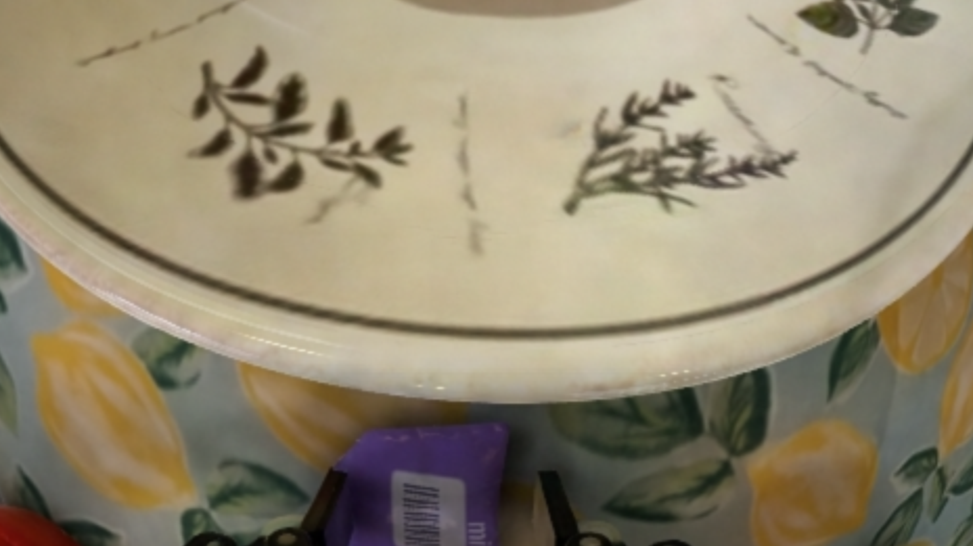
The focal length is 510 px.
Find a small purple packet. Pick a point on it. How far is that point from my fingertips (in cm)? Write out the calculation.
Where the fingertips would meet: pixel (443, 489), depth ≈ 16.5 cm
Small purple packet: pixel (434, 517), depth ≈ 15.4 cm
Forward = object depth − fingertip depth = 15.4 − 16.5 = -1.1 cm
Right of the fingertips ≈ -0.3 cm
Down from the fingertips ≈ 0.6 cm
Distance = √(forward² + right² + down²) = √((-1.1)² + (-0.3)² + 0.6²) = 1.3 cm
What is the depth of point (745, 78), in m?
0.11
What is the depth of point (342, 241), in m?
0.09
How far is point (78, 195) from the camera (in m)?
0.07
